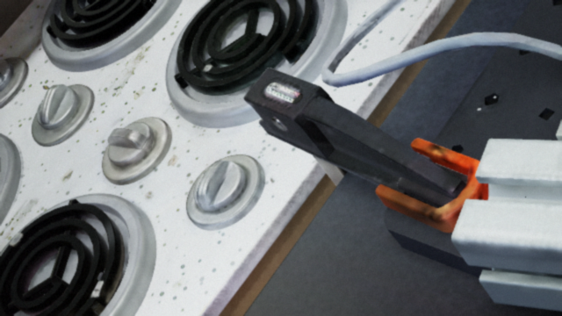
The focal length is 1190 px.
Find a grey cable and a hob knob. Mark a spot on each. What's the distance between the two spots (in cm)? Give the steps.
Grey cable: pixel (486, 39), depth: about 41.9 cm
Hob knob: pixel (207, 193), depth: about 70.4 cm
Offset in the image plane: about 13.2 cm
Depth offset = 70.4 - 41.9 = 28.5 cm
Straight-line distance = sqrt(offset in the image plane^2 + depth offset^2) = sqrt(13.2^2 + 28.5^2) = 31.4 cm
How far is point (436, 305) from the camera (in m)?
0.420
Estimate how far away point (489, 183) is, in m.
0.378
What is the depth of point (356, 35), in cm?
48.3
